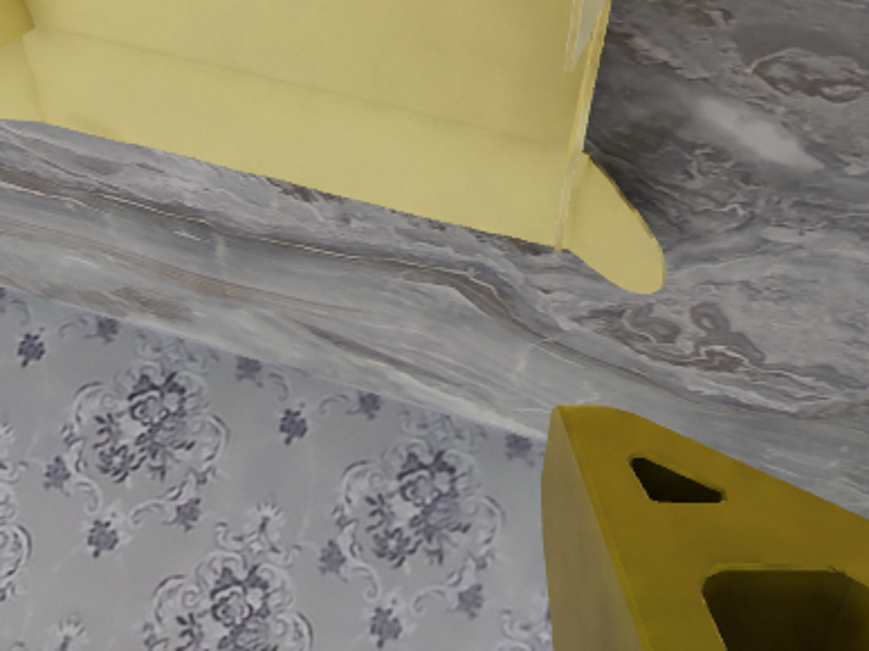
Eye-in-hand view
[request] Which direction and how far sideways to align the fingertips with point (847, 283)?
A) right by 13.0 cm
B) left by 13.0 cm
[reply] A
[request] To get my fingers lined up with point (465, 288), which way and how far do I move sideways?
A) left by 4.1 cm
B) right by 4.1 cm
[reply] B
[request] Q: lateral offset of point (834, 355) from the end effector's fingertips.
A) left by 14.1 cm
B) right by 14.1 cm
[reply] B
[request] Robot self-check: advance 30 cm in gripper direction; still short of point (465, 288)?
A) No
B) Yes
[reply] A
